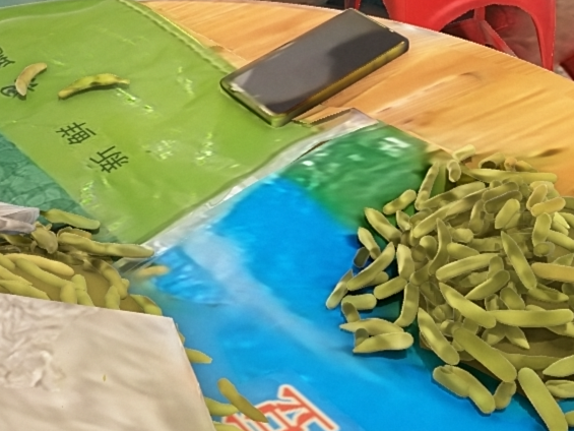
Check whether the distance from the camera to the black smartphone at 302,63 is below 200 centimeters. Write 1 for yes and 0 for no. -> 1
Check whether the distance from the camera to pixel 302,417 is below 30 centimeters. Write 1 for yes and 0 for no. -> 0
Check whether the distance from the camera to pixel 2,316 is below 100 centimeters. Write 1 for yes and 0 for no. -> 1
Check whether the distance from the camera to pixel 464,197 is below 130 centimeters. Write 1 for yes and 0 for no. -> 1
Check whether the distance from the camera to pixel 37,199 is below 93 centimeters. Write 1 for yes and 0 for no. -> 1
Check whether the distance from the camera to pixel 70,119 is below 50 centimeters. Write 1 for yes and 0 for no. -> 0
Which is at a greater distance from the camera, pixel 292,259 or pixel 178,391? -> pixel 292,259
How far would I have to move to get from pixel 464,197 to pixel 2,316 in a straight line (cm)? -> 31
